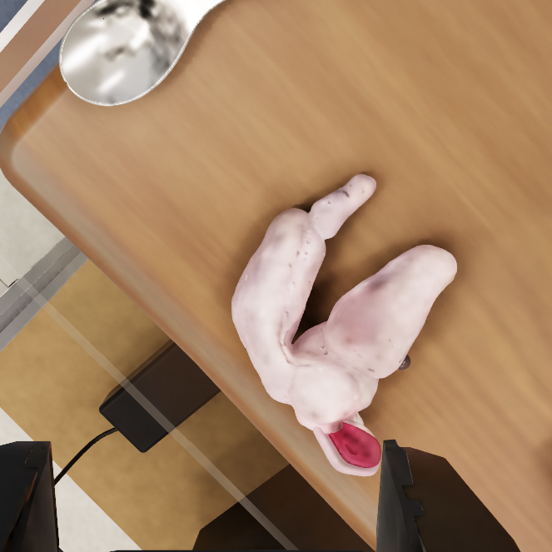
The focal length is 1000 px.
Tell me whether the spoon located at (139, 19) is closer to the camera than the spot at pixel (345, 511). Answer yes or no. Yes
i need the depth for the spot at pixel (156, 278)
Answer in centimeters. 29.4cm
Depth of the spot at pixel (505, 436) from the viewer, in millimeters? 294mm
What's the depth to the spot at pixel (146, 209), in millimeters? 286mm
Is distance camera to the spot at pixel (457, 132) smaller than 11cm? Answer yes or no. No
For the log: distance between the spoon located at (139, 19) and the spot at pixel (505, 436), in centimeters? 15.8cm
